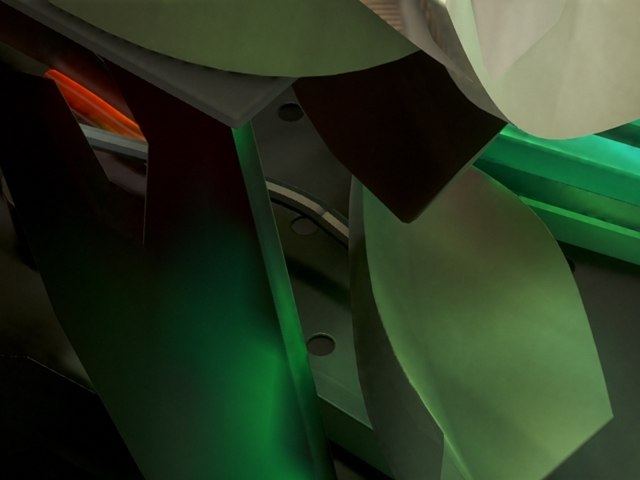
Which would the camera see as farther away: the spot at pixel (97,81) or the spot at pixel (565,110)?
spot at pixel (97,81)

In terms of distance to the camera, which is greater: the spot at pixel (440,157) or the spot at pixel (457,34)?
spot at pixel (440,157)

What is the direct line distance between the spot at pixel (404,236) and the spot at pixel (97,81)? [cm] Leave out the unit.
11.4

what depth is the spot at pixel (119,397) at
[cm] Leave out the unit.
62.5

